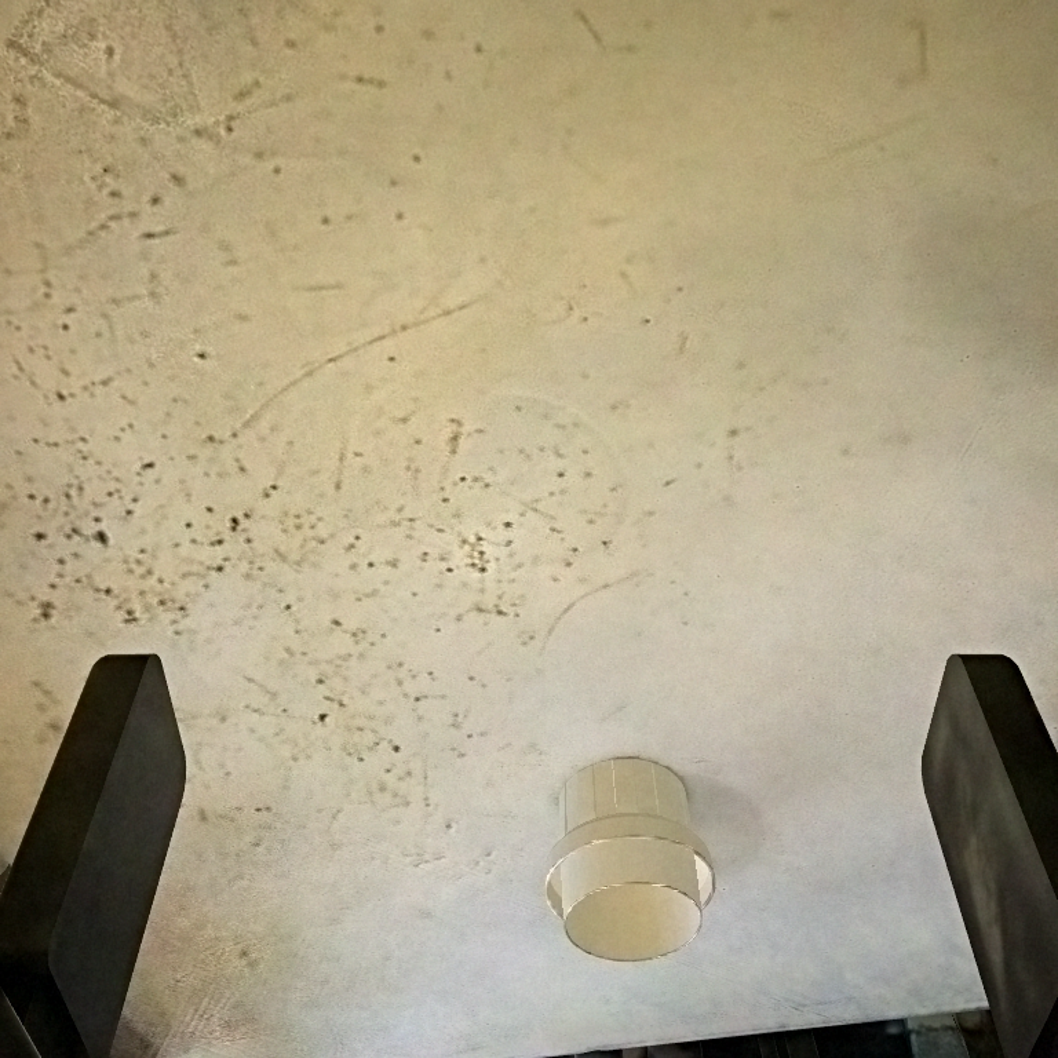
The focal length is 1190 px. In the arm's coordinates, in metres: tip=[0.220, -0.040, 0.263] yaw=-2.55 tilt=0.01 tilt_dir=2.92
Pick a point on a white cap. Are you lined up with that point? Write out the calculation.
White cap: pixel (653, 894)
Going straight down, the gripper lands at: (530, 30)
Gap right in the image: about 0.056 m
Gap up in the image: about -0.363 m
Image right, in the arm's axes = (cos(yaw), sin(yaw)) = (cos(-2.55), sin(-2.55)) = (-0.830, -0.558)
Image up, in the arm's axes = (-sin(yaw), cos(yaw)) = (0.558, -0.830)
Move = gap right * image right + gap up * image up = 0.056 * (-0.830, -0.558) + (-0.363) * (0.558, -0.830) = (-0.249, 0.270) m
Goal = tip + move = (0.220, -0.040) + (-0.249, 0.270) = (-0.029, 0.230) m
Distance to move = sqrt((-0.249)^2 + 0.270^2) = 0.367 m
Lined up (within 0.02 m)? 0.367 >= 0.02, so no
